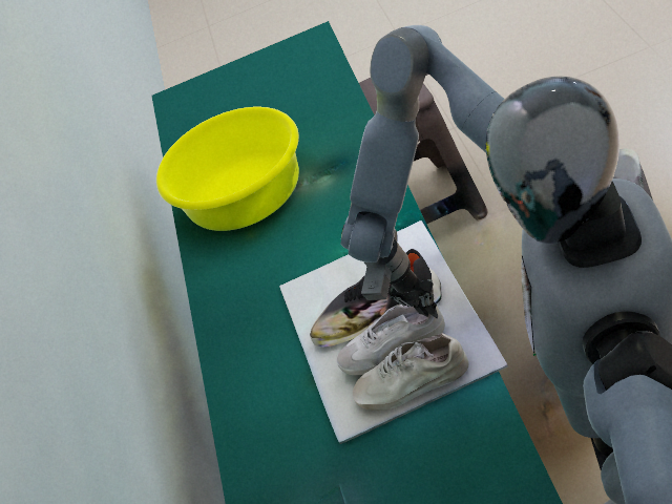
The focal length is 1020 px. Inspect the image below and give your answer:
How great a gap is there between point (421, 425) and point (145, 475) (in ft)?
1.972

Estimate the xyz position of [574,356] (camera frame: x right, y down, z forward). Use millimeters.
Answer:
(340, 149, 1457)

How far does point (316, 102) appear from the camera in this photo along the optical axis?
297.2cm

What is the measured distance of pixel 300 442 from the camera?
2087 millimetres

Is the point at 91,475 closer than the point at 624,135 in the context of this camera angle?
Yes

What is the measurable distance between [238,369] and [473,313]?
53.9cm

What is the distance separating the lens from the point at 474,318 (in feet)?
7.116

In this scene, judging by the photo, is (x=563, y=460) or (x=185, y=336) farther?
(x=185, y=336)

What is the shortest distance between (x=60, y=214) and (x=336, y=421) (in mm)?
794

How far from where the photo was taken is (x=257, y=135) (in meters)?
2.837

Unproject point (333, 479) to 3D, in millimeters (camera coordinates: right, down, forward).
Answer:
(-5, 444, 1995)

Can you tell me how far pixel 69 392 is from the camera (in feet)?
6.271

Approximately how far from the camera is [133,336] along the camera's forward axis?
8.244 ft

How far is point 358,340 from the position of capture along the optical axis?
2143 mm

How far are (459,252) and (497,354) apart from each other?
1.351 metres

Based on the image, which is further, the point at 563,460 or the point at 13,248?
the point at 563,460

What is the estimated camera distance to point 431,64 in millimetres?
1727
